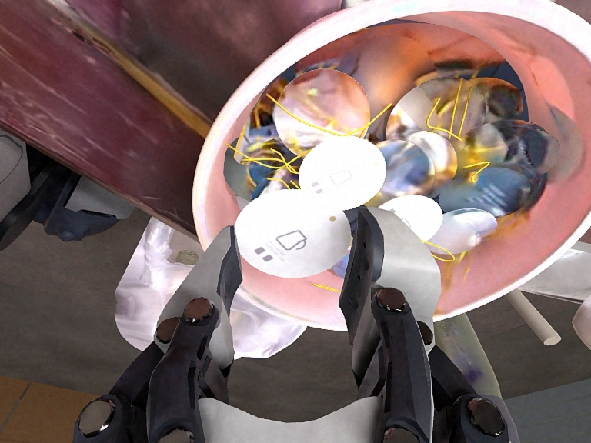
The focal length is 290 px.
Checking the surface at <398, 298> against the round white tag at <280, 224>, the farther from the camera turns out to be the round white tag at <280, 224>.
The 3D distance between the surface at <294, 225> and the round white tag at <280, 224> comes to 6 millimeters.
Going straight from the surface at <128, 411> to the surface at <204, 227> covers 100 millimeters.
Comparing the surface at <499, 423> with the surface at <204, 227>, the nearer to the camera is the surface at <499, 423>.
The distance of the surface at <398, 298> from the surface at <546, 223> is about 170 millimeters.
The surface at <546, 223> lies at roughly 182 millimeters from the camera.
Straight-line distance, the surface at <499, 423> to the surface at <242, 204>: 178 millimeters.
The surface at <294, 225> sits 123 millimeters from the camera.
